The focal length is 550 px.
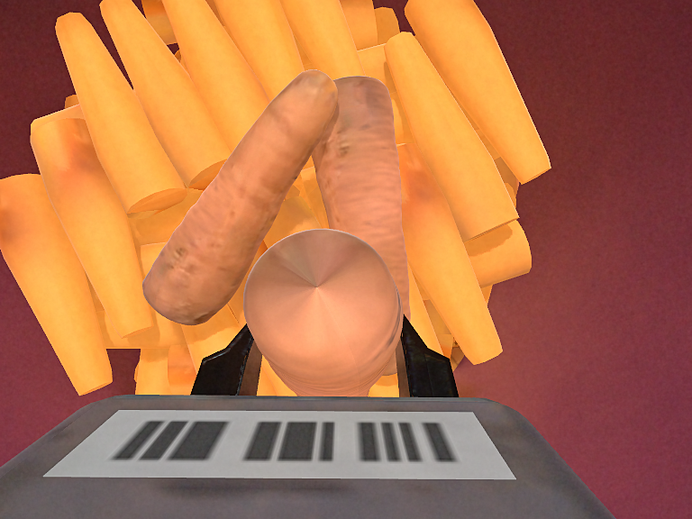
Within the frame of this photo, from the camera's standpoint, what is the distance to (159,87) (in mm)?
333

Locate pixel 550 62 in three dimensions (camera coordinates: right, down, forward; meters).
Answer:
(0.136, -0.131, 0.363)

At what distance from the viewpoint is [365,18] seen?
36.9 cm

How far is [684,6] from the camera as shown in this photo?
0.24 metres

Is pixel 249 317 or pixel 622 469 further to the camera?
pixel 622 469

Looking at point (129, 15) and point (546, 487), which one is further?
point (129, 15)

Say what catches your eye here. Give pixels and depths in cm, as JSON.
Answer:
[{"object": "carrot", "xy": [305, 329], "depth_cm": 13.2}]

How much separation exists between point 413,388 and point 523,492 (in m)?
0.11

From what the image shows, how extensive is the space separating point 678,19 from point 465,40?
0.12m

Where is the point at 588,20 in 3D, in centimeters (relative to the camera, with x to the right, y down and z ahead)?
(13.7, -13.5, 31.0)

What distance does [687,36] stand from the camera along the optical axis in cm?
24.3

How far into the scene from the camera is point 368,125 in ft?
0.94

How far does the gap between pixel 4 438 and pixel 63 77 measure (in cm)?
27.2

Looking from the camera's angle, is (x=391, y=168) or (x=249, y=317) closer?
(x=249, y=317)

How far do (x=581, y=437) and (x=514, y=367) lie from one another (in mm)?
140

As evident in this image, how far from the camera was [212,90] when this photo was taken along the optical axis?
0.33 m

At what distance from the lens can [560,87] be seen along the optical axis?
14.32 inches

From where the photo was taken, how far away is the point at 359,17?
0.37 metres
